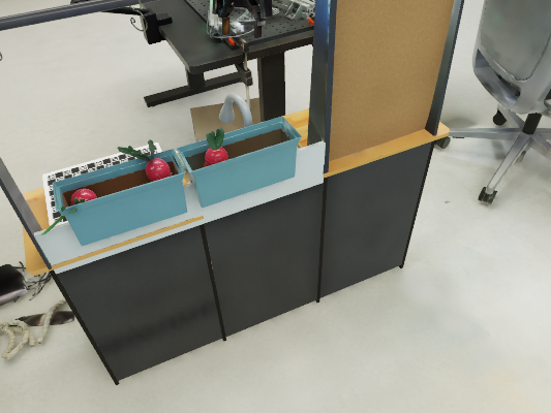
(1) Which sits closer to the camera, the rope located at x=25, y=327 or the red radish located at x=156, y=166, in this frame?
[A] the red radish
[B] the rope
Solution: [A]
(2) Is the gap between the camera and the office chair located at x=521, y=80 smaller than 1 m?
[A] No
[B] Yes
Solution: [A]
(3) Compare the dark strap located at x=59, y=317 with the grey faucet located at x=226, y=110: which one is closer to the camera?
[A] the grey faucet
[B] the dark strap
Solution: [A]
